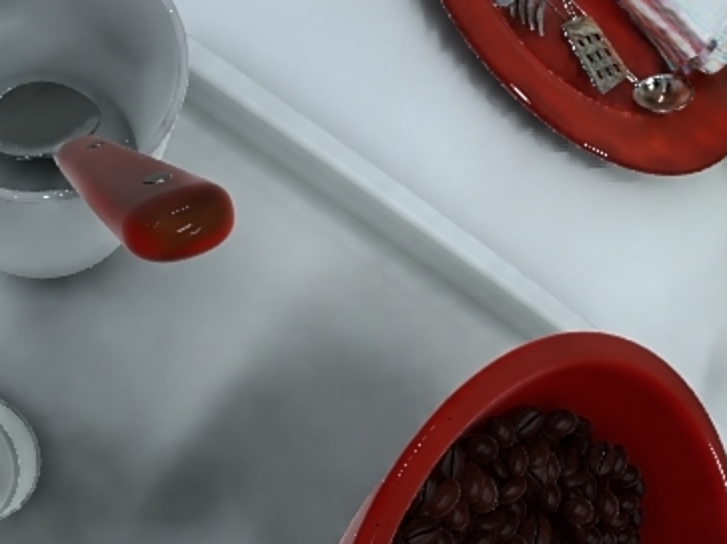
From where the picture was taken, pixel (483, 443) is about 186 mm away.
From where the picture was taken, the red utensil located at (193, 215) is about 104 mm away.
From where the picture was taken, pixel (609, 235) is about 359 mm away.
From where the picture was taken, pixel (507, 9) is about 362 mm away.
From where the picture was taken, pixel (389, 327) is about 301 mm away.
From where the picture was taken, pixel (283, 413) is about 276 mm away.
